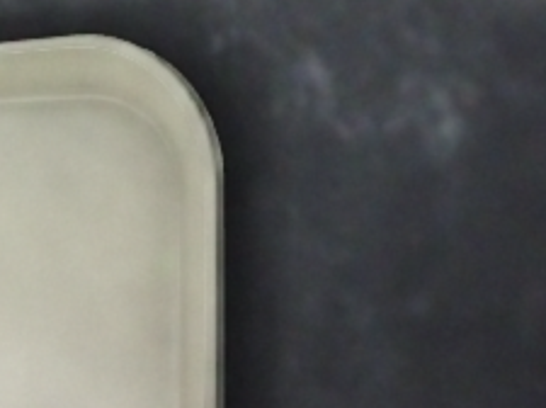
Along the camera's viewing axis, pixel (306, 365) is 126 mm out.
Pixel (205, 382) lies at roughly 114 mm from the camera.
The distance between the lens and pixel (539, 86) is 111 mm.
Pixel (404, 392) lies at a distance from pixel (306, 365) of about 22 mm.
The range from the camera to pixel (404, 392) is 123 mm.
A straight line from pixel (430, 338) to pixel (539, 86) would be 59 mm long.
